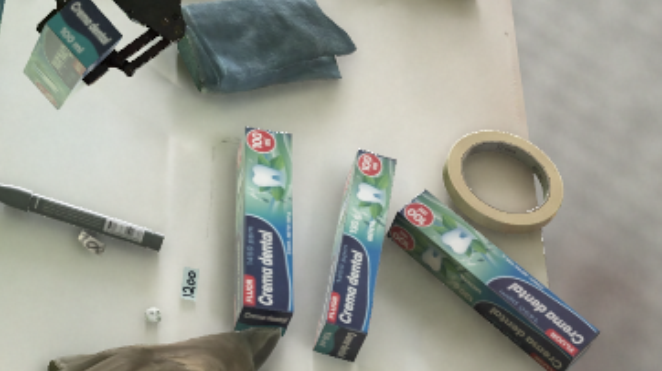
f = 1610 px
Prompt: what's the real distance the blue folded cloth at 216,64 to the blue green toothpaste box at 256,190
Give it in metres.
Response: About 0.14 m.

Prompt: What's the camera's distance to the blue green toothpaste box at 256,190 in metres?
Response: Estimated at 1.28 m.

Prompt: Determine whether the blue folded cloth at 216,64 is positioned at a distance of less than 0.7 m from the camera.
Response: no

